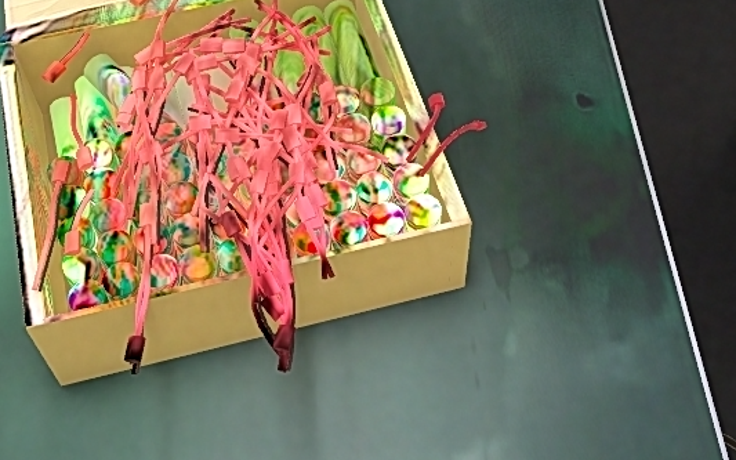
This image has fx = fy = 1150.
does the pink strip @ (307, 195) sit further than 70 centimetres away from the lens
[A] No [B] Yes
A
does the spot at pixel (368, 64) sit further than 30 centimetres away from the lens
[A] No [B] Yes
B
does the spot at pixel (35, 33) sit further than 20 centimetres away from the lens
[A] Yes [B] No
A
